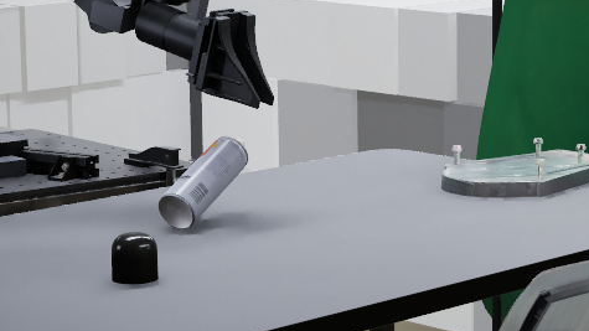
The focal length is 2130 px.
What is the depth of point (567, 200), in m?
2.857
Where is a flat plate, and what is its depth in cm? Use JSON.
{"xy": [476, 181], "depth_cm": 287.8}
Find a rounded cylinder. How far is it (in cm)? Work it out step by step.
Pixel: (135, 259)
Edges: (135, 231), (135, 283)
Size in the image = 283 - 231 = 52 px
Physical size ~ 5.8 cm
Distance from the camera = focal length * physical size / size in the image = 2130 * 5.8 / 52 = 237.6 cm
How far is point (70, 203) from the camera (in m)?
2.901
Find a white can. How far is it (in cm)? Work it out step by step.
Pixel: (223, 166)
Edges: (189, 166), (219, 195)
Size in the image = sqrt((219 - 189)**2 + (195 - 166)**2) = 42 px
Physical size ~ 5.2 cm
Distance from the camera = focal length * physical size / size in the image = 2130 * 5.2 / 42 = 263.7 cm
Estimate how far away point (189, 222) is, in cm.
268.2
